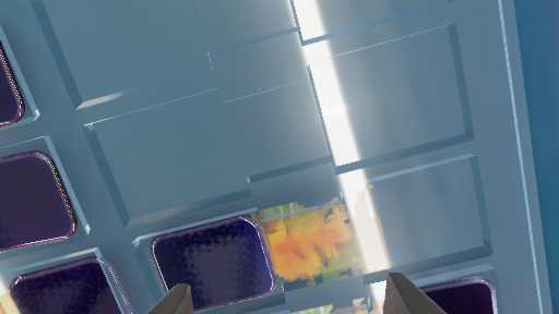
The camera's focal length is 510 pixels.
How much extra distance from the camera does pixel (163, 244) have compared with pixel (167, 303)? ~78 millimeters
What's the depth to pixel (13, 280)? ~182 millimeters
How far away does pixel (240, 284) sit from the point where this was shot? ~181 millimeters
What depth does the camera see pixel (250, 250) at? ~177 millimeters
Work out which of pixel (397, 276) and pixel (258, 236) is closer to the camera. pixel (397, 276)
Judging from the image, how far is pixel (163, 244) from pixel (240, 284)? ~31 millimeters
